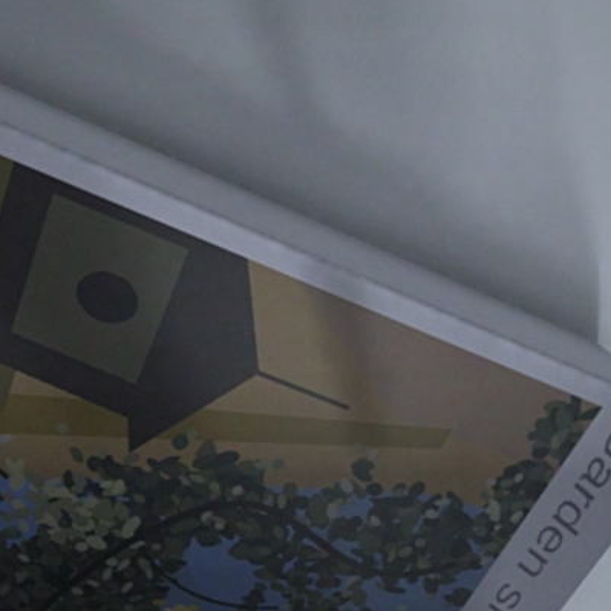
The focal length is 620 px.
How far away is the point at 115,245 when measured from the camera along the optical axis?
115 millimetres

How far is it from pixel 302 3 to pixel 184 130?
0.04 m

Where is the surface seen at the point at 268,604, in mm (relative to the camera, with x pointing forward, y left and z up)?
(143, 9, -70)

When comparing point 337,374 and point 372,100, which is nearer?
point 337,374

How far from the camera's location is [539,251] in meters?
0.17

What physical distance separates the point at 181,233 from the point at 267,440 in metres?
0.05

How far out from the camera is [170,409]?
0.13 metres

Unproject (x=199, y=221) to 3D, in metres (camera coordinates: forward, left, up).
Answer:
(0.114, 0.020, 0.015)

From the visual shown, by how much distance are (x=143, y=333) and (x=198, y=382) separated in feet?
0.05

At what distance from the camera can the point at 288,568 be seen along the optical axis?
0.461 feet

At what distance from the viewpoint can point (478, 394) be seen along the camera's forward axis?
129 mm

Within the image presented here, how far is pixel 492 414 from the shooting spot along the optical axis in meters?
0.13

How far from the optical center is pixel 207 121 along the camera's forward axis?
152 mm

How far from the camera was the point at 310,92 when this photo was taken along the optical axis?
0.497 ft

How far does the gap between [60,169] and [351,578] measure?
0.11m

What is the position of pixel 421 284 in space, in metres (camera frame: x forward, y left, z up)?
(0.141, -0.026, 0.005)

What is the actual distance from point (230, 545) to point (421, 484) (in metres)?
0.04

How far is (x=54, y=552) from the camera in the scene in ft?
0.44

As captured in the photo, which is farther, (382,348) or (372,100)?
(372,100)

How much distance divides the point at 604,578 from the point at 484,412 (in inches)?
4.50
